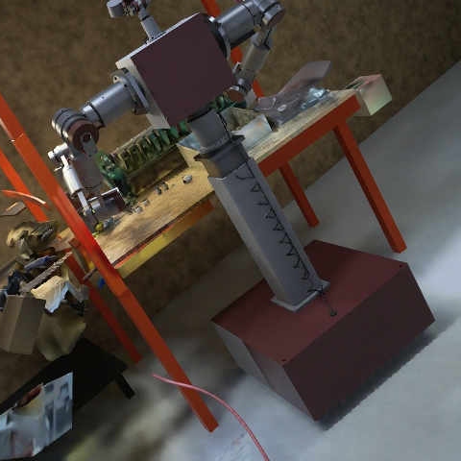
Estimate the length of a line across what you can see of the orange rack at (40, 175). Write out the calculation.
True size: about 65.4 cm
Edge pixels: (18, 137), (121, 292)
Size in the image = sqrt((121 - 18)^2 + (292 - 137)^2) = 186 px
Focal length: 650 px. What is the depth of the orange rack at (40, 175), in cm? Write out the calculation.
Depth = focal length * true size / size in the image = 650 * 65.4 / 186 = 228.5 cm
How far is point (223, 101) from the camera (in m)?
2.947
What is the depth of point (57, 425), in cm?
248.6
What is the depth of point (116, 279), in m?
2.317
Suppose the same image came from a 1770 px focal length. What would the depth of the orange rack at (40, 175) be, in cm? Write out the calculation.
Depth = focal length * true size / size in the image = 1770 * 65.4 / 186 = 622.4 cm
